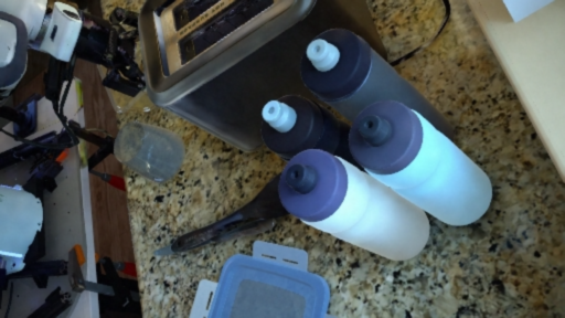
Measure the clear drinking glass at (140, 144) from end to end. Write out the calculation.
Physical span ≈ 10.9 cm
Opposite edges: (118, 133), (181, 165)
Span in pixels = sqrt((181 - 118)^2 + (165 - 133)^2) = 71 px
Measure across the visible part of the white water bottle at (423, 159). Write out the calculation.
Physical span ≈ 7.1 cm
Opposite edges: (400, 195), (441, 133)
Span in pixels = sqrt((441 - 400)^2 + (195 - 133)^2) = 74 px
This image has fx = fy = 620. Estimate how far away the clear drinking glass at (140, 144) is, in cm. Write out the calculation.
Depth = focal length * physical span / span in pixels = 620 * 10.9 / 71 = 95.2 cm
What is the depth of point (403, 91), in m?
0.62
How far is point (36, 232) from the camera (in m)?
1.21
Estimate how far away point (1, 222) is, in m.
1.16
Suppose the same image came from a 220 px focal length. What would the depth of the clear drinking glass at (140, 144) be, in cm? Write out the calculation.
Depth = focal length * physical span / span in pixels = 220 * 10.9 / 71 = 33.8 cm
